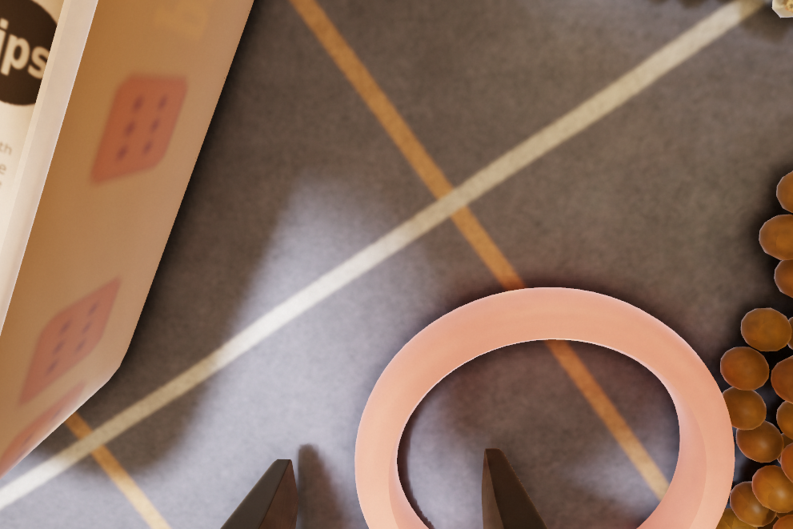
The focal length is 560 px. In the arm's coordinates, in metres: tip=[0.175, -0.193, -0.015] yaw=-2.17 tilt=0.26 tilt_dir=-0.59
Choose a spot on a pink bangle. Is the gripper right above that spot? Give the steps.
Pink bangle: at (563, 310)
Spot straight below the gripper: (390, 451)
Gap right in the picture ≈ 0.032 m
Gap up in the picture ≈ 0.036 m
Picture right, in the arm's axes = (cos(yaw), sin(yaw)) = (cos(-2.17), sin(-2.17)) = (-0.564, -0.826)
Picture up, in the arm's axes = (-sin(yaw), cos(yaw)) = (0.826, -0.564)
Move = gap right × picture right + gap up × picture up = 0.032 × (-0.564, -0.826) + 0.036 × (0.826, -0.564) = (0.012, -0.047) m
Goal = tip + move = (0.175, -0.193) + (0.012, -0.047) = (0.187, -0.240) m
Distance to move = √(0.012² + (-0.047)²) = 0.049 m
Lined up (within 0.02 m)? 0.049 ≥ 0.02, so no
